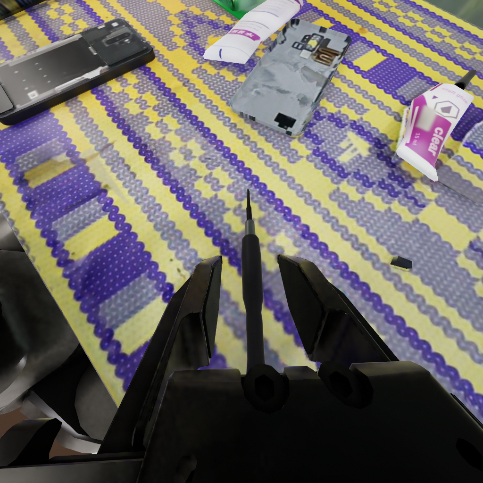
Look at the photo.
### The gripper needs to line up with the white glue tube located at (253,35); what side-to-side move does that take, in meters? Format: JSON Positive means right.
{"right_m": 0.012}

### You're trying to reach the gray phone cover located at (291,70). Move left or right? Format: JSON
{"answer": "right"}

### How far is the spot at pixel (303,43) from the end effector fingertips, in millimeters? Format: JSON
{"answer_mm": 256}

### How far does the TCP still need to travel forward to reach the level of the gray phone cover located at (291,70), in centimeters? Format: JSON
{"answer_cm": 14.2}

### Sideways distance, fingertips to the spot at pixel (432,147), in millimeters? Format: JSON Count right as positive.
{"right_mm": 153}

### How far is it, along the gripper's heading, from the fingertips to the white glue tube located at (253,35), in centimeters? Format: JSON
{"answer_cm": 14.9}

